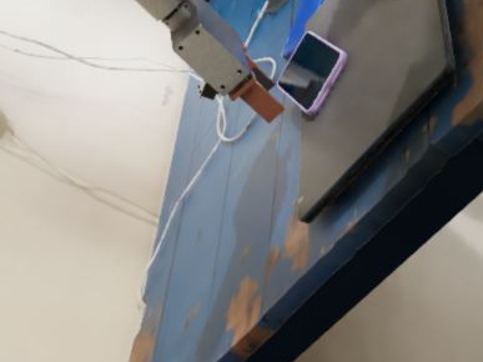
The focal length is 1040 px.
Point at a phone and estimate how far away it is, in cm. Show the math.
Position in the image: (300, 79)
Edges: (294, 102), (328, 42)
Size in pixels = √((328 − 294)² + (102 − 42)²) = 69 px
Real size ≈ 8.2 cm
Distance from the camera = focal length × real size / size in pixels = 1040 × 8.2 / 69 = 123.6 cm
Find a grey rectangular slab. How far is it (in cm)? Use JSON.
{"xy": [387, 53], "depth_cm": 109.1}
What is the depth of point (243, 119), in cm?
147.9
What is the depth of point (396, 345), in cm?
178.0
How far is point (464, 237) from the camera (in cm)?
210.7
